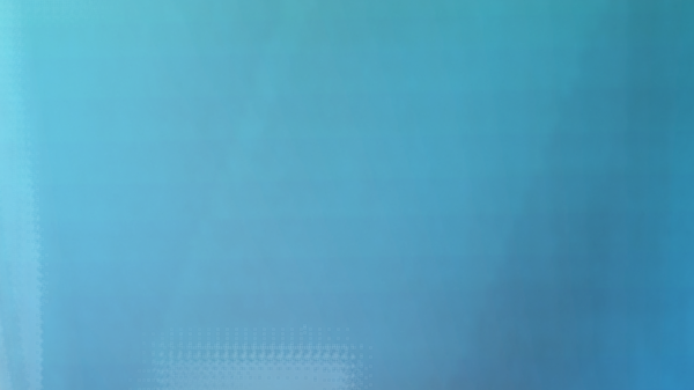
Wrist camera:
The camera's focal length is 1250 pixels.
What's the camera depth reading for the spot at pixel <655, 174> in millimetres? ~93 millimetres.
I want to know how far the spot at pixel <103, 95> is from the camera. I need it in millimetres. ~93 millimetres.
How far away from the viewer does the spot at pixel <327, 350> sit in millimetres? ~101 millimetres.
